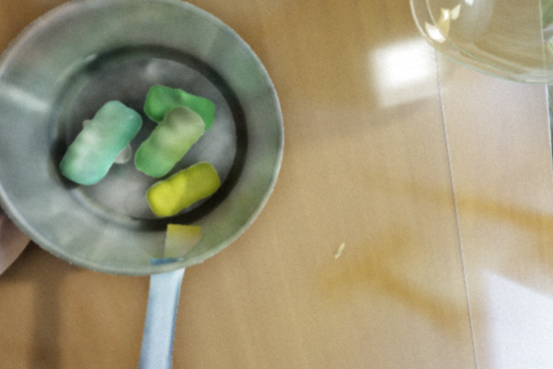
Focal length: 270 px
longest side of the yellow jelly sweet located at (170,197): 0.9 inches
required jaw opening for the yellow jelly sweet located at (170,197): 0.4 inches
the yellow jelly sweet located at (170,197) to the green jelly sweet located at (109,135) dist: 0.9 inches
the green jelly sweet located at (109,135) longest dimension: 0.9 inches
